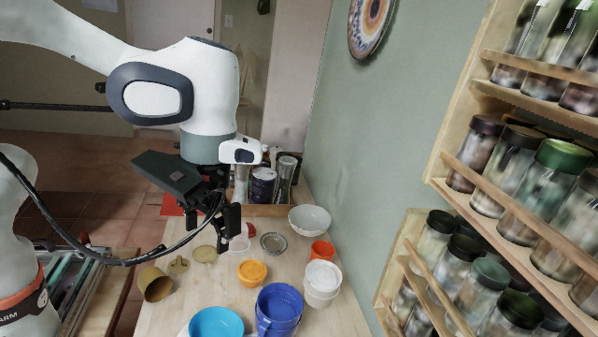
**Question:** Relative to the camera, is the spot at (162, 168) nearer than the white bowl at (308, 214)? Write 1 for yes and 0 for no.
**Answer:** 1

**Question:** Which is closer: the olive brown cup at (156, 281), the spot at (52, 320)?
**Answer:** the spot at (52, 320)

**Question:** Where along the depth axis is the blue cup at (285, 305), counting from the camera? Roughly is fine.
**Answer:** about 77 centimetres

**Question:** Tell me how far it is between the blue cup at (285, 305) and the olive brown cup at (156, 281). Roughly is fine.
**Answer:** about 33 centimetres

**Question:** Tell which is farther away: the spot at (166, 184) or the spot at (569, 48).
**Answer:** the spot at (166, 184)

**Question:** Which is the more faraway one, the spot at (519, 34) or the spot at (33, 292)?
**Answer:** the spot at (33, 292)

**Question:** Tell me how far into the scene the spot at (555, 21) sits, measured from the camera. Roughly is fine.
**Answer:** about 30 centimetres

